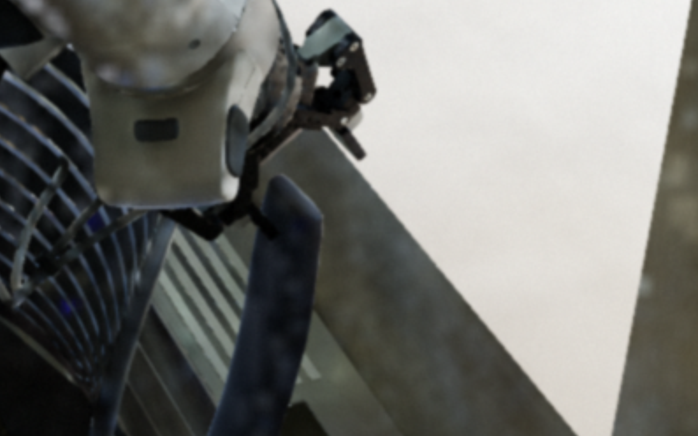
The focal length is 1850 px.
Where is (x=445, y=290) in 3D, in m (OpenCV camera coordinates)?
(0.065, 0.049, 1.237)

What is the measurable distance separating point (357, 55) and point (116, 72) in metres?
0.176

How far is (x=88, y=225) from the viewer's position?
1.301 metres

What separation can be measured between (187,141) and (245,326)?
280mm

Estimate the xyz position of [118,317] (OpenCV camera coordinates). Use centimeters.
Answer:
(-15.1, 6.5, 122.6)

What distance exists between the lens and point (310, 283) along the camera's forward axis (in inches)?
41.42

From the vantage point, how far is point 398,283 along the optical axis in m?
1.309

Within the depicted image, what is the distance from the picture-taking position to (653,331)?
1.003 metres

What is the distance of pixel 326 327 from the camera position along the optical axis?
1.447m

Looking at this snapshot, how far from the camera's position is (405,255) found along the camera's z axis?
1.283 metres

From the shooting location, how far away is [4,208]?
139.6 cm

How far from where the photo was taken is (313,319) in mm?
1454

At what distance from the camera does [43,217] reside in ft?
4.460

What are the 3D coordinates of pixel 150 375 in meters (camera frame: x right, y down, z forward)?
(-0.162, 0.129, 1.520)
